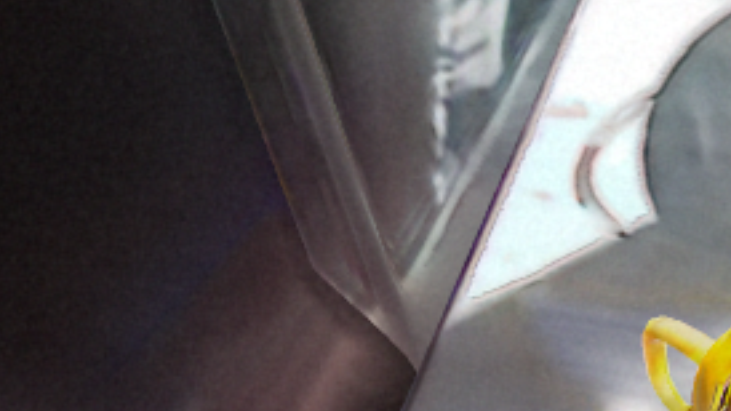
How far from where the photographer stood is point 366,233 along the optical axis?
4.514 ft

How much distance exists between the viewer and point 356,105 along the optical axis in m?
1.205

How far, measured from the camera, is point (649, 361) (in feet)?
2.819

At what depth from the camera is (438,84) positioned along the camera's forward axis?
1219 millimetres

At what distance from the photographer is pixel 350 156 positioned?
4.172 ft

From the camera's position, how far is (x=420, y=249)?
4.252 ft

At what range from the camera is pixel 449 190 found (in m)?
1.276

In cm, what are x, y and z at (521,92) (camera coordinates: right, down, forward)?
(8.3, -6.0, 122.6)

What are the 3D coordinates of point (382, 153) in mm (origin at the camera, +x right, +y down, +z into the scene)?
(9, -28, 1234)

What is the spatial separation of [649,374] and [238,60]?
0.569 meters

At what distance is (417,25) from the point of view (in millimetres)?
1185

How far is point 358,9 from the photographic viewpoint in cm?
115.8

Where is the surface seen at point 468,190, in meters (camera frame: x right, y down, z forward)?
(0.057, -0.008, 1.283)
